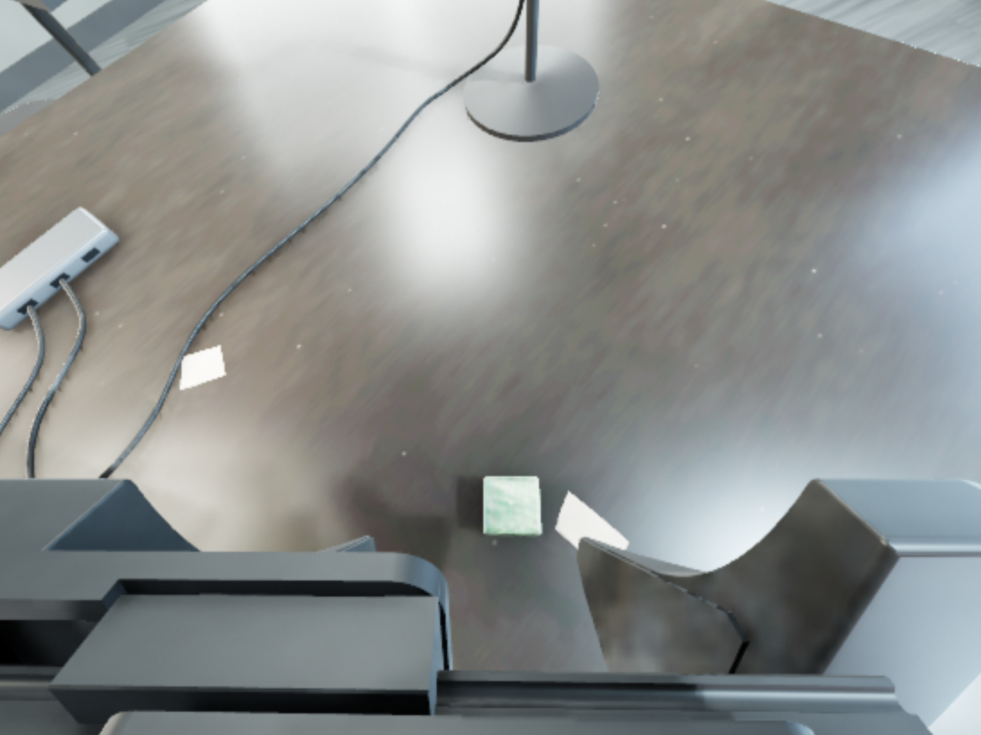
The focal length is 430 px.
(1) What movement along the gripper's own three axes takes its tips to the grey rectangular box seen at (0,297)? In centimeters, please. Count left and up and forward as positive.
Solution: 37.2, 2.4, 20.5
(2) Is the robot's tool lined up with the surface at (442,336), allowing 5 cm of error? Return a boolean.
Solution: True
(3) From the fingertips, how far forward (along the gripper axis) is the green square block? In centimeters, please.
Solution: 6.3
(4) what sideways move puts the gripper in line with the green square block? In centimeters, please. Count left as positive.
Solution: -2.4
